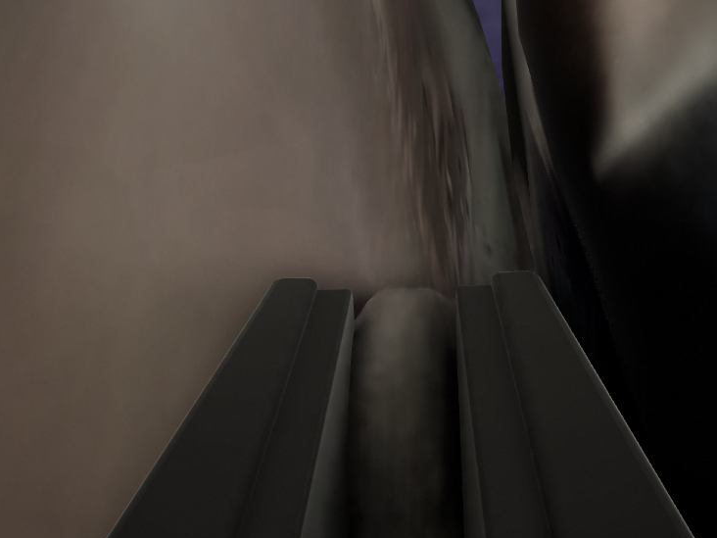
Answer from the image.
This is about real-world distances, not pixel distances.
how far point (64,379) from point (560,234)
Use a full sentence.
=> Point (560,234) lies at a distance from point (64,379) of about 65 millimetres.
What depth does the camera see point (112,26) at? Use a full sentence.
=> Looking through the camera, point (112,26) is about 122 millimetres away.
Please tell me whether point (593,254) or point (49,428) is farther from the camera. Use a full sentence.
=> Out of point (593,254) and point (49,428), the one further from the camera is point (49,428).
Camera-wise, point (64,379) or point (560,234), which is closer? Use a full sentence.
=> Of the two, point (64,379) and point (560,234), the one nearest the camera is point (560,234).
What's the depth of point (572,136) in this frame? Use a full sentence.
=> The distance from the camera to point (572,136) is 66 millimetres.
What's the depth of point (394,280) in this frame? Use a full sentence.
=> The range from the camera to point (394,280) is 84 millimetres.
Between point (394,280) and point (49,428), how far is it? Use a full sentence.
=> The vector from point (49,428) to point (394,280) has a length of 49 millimetres.
